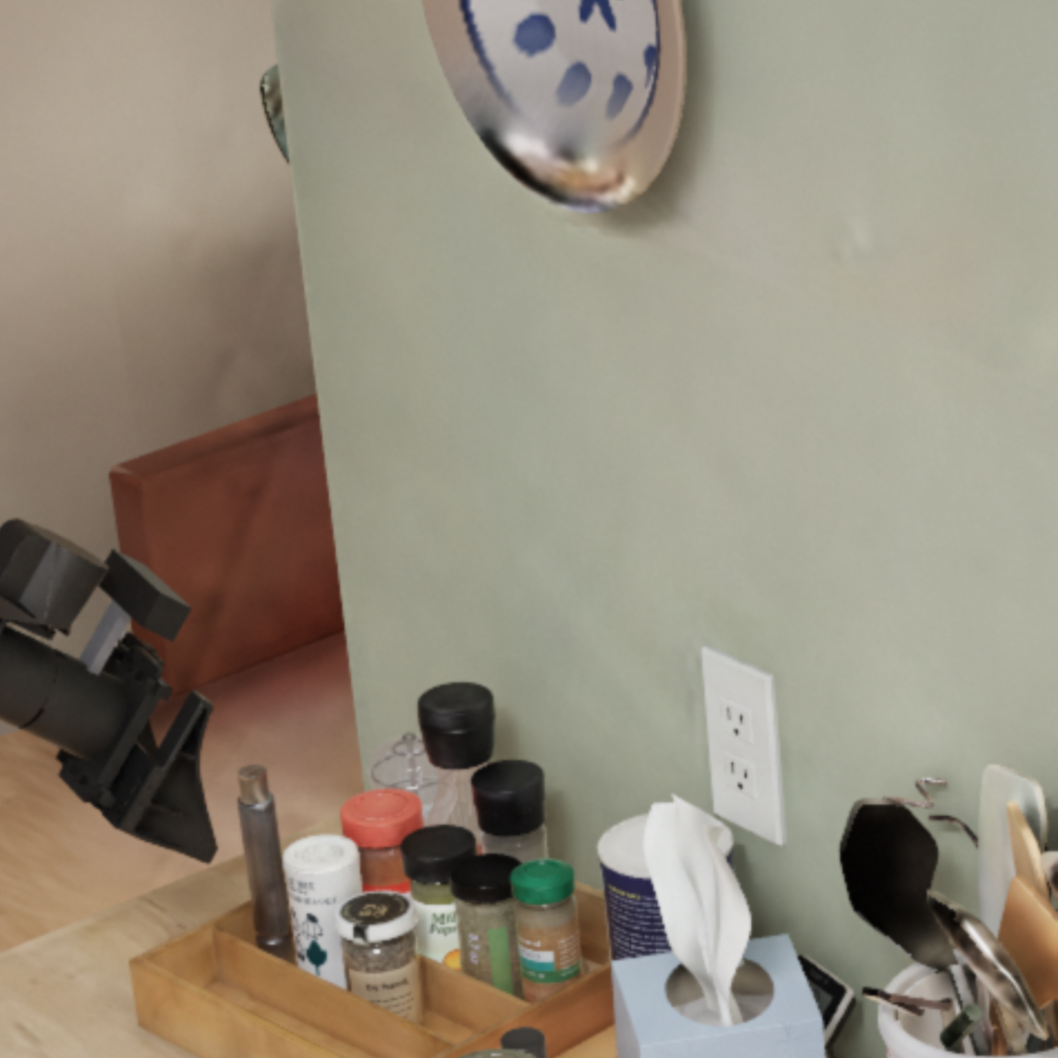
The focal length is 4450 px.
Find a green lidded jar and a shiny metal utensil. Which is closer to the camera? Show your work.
Green lidded jar: pixel (554, 945), depth ≈ 288.9 cm
Shiny metal utensil: pixel (983, 963), depth ≈ 242.4 cm
Comparison: 242.4 < 288.9
Answer: shiny metal utensil
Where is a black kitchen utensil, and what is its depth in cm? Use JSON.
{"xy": [903, 867], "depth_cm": 261.5}
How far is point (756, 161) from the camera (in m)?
2.628
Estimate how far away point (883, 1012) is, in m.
2.570
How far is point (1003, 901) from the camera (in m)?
2.587
